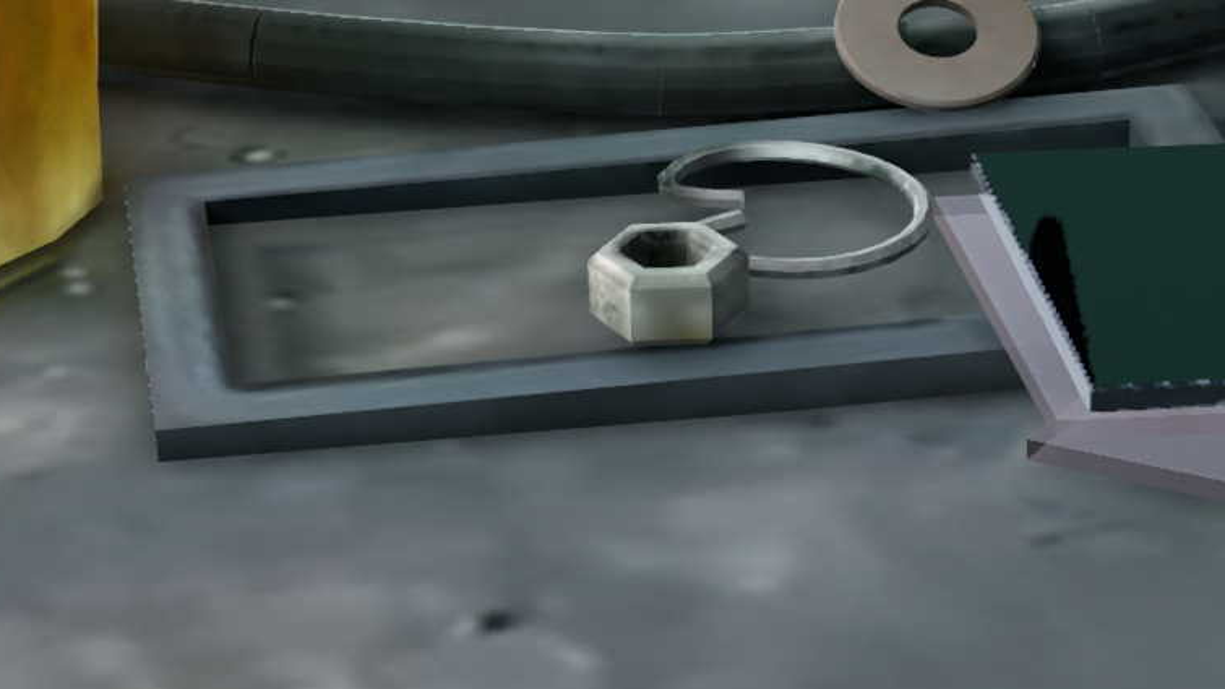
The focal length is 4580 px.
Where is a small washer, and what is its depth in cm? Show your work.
Location: (875, 52)
Opposite edges: (838, 55), (1038, 55)
Apparent size = 1038 − 838 = 200 px
True size ≈ 2.3 cm
Depth = focal length × true size ÷ apparent size = 4580 × 2.3 ÷ 200 = 52.7 cm
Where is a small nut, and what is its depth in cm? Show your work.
Location: (704, 281)
Opposite edges: (589, 287), (749, 281)
Apparent size = √((749 − 589)² + (287 − 281)²) = 160 px
True size ≈ 1.7 cm
Depth = focal length × true size ÷ apparent size = 4580 × 1.7 ÷ 160 = 48.7 cm
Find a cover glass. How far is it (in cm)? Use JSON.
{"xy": [993, 271], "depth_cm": 47.2}
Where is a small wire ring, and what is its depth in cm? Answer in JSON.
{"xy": [692, 162], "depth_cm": 50.8}
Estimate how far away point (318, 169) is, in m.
0.516
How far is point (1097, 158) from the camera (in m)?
0.488
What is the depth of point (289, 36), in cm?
53.2
